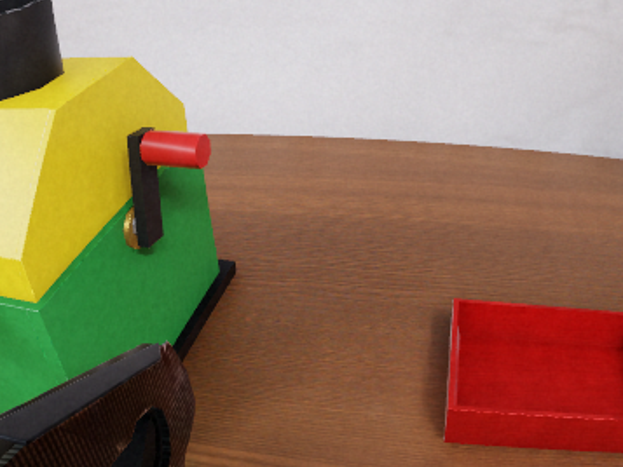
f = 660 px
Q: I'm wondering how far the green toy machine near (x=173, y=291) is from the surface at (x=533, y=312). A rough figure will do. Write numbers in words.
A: twenty-two centimetres
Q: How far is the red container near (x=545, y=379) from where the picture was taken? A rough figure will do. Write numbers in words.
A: thirty-six centimetres
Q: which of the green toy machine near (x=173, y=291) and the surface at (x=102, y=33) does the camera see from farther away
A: the surface at (x=102, y=33)
